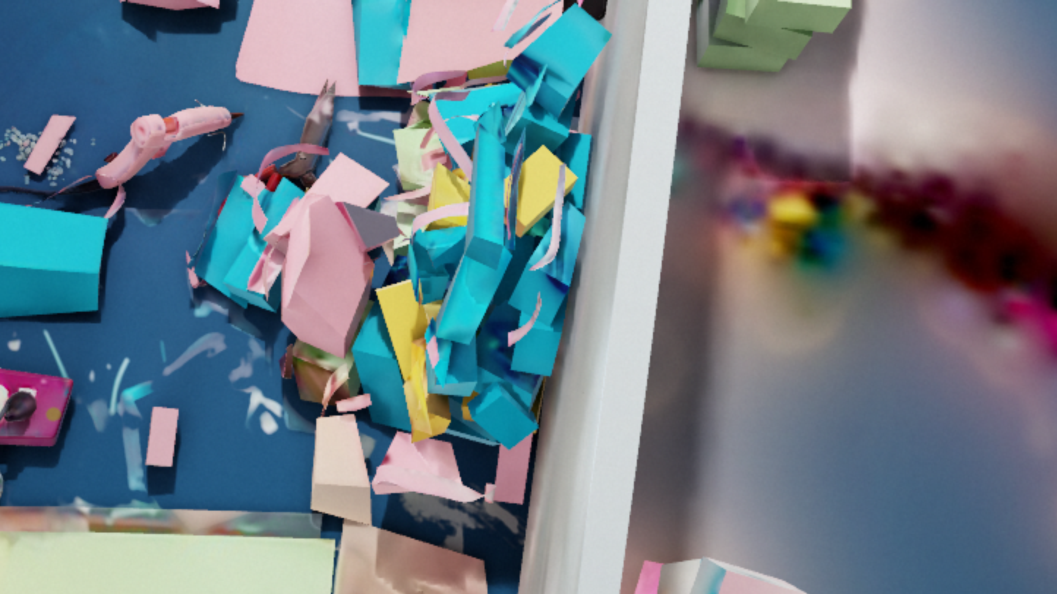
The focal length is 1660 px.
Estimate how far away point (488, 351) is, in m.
1.436
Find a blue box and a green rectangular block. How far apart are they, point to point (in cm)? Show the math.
Blue box: at (27, 280), depth ~ 150.1 cm
Green rectangular block: at (737, 25), depth ~ 159.5 cm
Difference in the image plane ~ 69.3 cm
Depth difference = 159.5 - 150.1 = 9.4 cm
Straight-line distance = sqrt(difference in the image plane**2 + depth difference**2) = sqrt(69.3**2 + 9.4**2) = 69.9 cm
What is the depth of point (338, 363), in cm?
154.1
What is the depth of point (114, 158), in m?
1.539
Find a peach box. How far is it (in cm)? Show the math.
Pixel: (335, 493)
Opposite edges: (341, 516), (345, 415)
Span in the image = sqrt((345 - 341)**2 + (516 - 415)**2) = 101 px
Physical span ~ 9.7 cm
Depth = focal length * physical span / span in the image = 1660 * 9.7 / 101 = 159.4 cm
